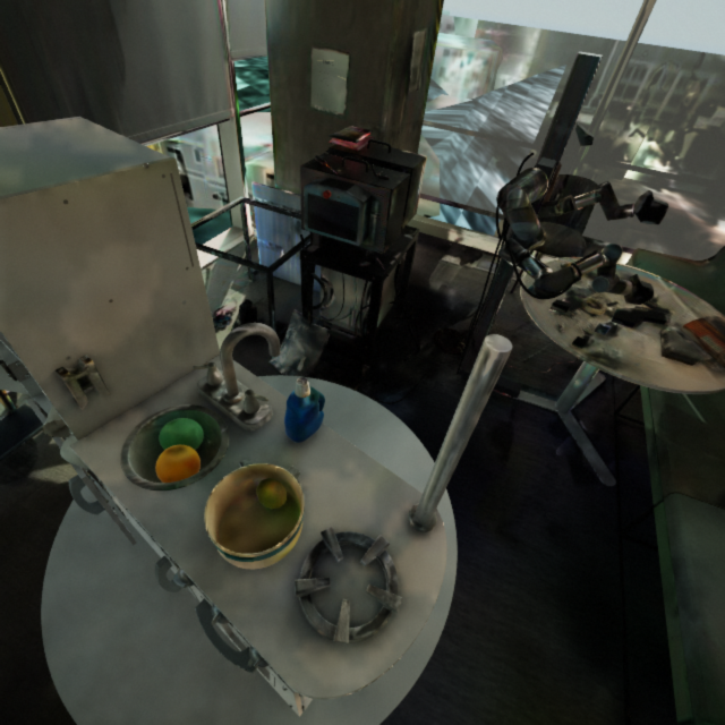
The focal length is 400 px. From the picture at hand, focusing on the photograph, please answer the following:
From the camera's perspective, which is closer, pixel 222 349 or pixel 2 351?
pixel 222 349

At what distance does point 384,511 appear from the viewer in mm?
612

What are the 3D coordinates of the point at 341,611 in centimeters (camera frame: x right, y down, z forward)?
(-2.6, 30.4, 48.9)

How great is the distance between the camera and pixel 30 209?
45.7 cm

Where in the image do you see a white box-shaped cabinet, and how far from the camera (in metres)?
(68,273), 0.522 metres

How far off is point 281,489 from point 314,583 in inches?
4.93

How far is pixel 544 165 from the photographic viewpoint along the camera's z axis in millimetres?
1527

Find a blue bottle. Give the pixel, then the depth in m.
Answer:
(303, 410), 0.629 m

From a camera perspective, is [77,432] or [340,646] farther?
[77,432]

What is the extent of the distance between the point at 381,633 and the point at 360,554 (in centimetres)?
9.7

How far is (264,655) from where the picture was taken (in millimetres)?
472

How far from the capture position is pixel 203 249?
7.067 feet

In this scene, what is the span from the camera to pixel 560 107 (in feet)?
4.871

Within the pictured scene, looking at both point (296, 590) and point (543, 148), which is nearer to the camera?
point (296, 590)

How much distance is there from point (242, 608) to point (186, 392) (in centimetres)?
39.2

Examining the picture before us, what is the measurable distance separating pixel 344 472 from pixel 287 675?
0.270 meters

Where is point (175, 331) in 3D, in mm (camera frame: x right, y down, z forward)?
(-330, -55, 704)

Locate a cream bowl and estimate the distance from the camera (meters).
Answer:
[231,529], 0.545 meters

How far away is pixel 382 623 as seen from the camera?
1.626 ft

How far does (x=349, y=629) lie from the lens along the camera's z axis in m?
0.488
